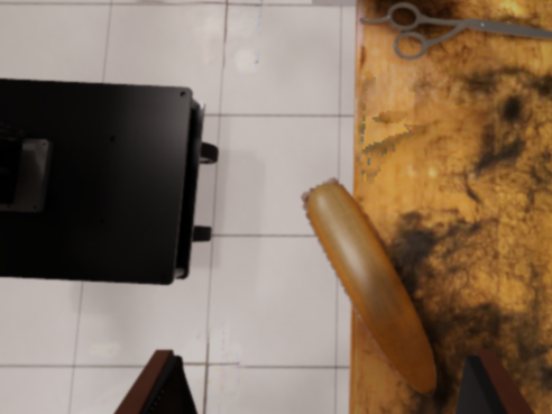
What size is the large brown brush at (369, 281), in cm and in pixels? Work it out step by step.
Physical span ~ 14.6 cm
Endpoints: (316, 184), (431, 394)
Apparent span = sqrt((431 - 316)**2 + (394 - 184)**2) = 239 px
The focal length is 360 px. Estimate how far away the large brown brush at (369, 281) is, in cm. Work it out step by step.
Distance = focal length * physical span / apparent span = 360 * 14.6 / 239 = 22.0 cm
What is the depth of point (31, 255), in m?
0.813
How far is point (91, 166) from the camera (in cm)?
83.9
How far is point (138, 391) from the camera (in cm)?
8.0
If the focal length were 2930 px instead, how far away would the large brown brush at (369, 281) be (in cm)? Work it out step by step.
Distance = focal length * physical span / apparent span = 2930 * 14.6 / 239 = 179.0 cm
